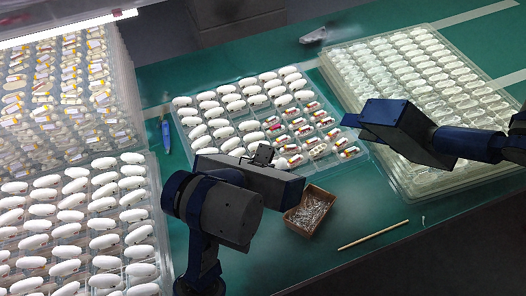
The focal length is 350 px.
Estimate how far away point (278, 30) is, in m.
1.38
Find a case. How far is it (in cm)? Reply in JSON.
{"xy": [138, 238], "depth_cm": 76.3}
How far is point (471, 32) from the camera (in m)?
1.28
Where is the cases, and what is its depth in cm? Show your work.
Location: (66, 201)
Endpoints: (64, 238), (80, 167)
Apparent size = √((80 - 64)² + (238 - 167)²) = 73 px
Physical size ≈ 17.6 cm
Distance = focal length × physical size / apparent size = 350 × 17.6 / 73 = 84.4 cm
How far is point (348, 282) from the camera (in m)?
1.48
